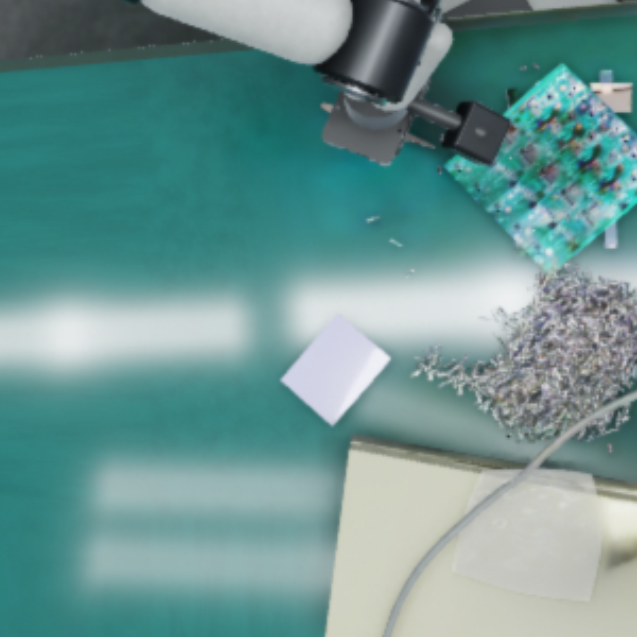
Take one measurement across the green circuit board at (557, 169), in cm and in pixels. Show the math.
True size ≈ 14.9 cm
Edge pixels: (500, 224), (616, 114)
Size in the image = √((616 − 500)² + (224 − 114)²) = 160 px
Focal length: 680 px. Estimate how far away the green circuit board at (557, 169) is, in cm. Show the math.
Distance = focal length × true size ÷ size in the image = 680 × 14.9 ÷ 160 = 63.3 cm
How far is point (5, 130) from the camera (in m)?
0.794
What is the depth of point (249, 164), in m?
0.730
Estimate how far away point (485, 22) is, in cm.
68.5
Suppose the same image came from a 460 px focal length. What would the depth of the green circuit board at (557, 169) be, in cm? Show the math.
Distance = focal length × true size ÷ size in the image = 460 × 14.9 ÷ 160 = 42.8 cm
